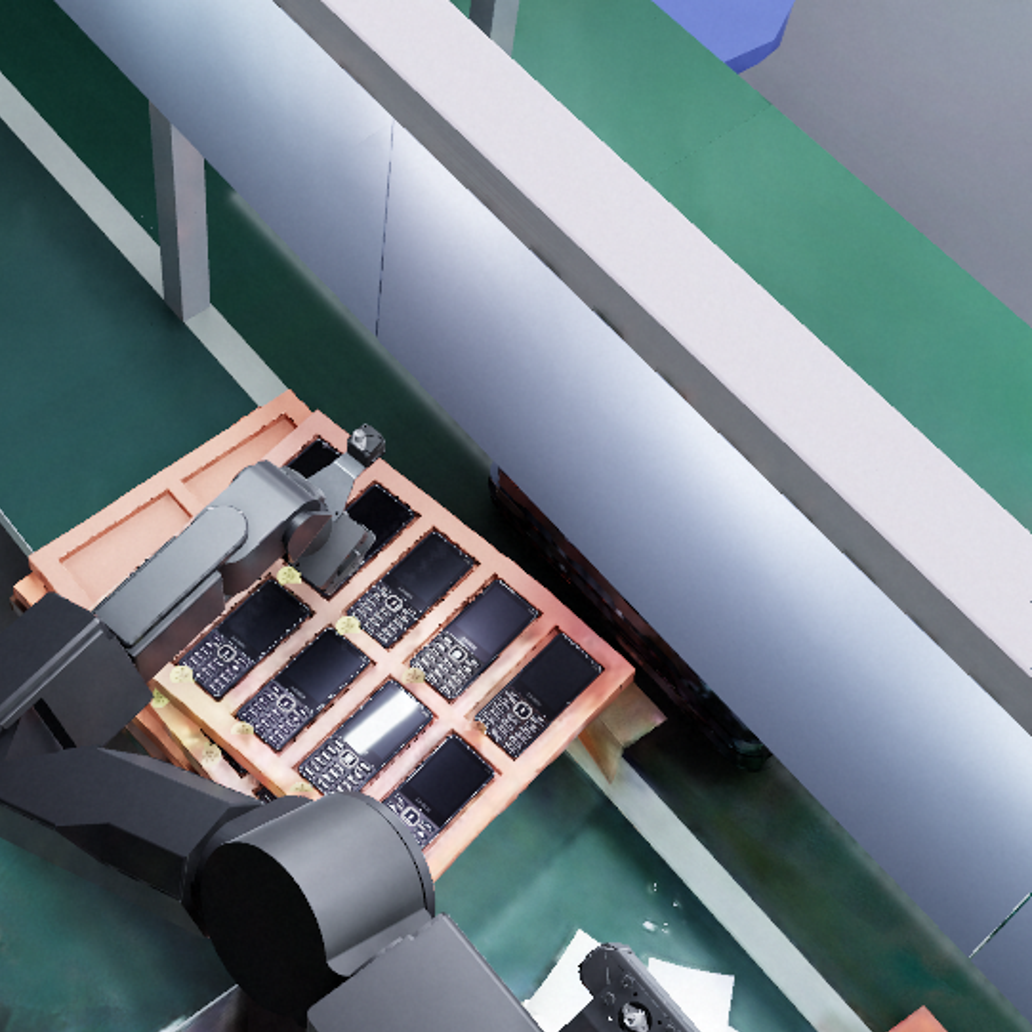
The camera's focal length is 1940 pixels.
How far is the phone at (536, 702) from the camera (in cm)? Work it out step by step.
True span ≈ 5.4 cm
Endpoints: (513, 679), (554, 720)
Span in the image = √((554 - 513)² + (720 - 679)²) = 58 px
Distance from the camera = focal length · true span / span in the image = 1940 · 5.4 / 58 = 180.6 cm
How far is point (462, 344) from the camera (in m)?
1.342
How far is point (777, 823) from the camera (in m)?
1.859
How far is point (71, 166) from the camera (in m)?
2.262
